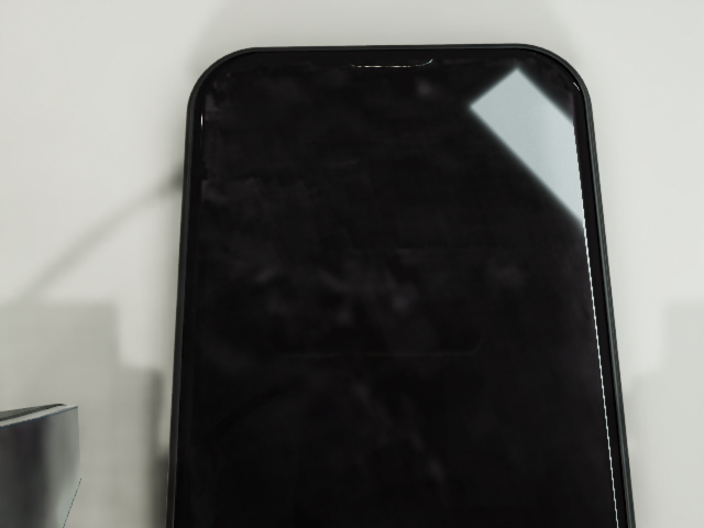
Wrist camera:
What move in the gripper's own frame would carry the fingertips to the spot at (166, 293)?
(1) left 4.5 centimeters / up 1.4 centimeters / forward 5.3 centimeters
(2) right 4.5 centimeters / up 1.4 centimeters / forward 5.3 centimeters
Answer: 1
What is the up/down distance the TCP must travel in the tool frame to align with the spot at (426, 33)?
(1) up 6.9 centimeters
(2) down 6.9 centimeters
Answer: 1
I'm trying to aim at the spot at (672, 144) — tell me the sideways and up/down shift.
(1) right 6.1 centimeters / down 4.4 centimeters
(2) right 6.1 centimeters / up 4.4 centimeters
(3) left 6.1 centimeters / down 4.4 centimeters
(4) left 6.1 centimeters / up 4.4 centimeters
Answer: 2
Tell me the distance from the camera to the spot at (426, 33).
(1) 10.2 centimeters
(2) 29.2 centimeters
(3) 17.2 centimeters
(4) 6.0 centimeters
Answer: 3
